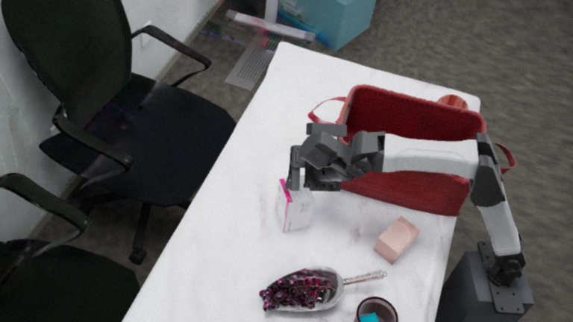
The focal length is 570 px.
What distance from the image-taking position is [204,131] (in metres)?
2.009

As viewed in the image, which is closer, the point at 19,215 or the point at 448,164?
the point at 448,164

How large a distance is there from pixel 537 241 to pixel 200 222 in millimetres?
1622

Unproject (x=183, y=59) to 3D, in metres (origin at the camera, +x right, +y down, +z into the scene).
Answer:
(-0.526, -0.522, 2.910)

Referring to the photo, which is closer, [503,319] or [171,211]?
[503,319]

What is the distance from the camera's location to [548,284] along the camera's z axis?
7.426 ft

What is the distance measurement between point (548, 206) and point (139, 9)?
197.3 cm

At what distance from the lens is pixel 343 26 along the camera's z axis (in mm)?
2993

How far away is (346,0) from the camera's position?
291.1 cm

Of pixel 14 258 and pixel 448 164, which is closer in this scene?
pixel 448 164

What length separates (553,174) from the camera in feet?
8.756

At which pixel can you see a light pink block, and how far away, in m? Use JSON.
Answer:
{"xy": [390, 246], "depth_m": 1.358}

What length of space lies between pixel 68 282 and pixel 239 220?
545mm

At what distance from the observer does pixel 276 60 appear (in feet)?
6.087

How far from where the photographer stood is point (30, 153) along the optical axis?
1.948 metres

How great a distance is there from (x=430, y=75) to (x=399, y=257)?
6.086 feet

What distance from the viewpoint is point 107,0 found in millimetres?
1843

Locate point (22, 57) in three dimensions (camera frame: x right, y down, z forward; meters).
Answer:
(-0.809, -0.319, 1.738)
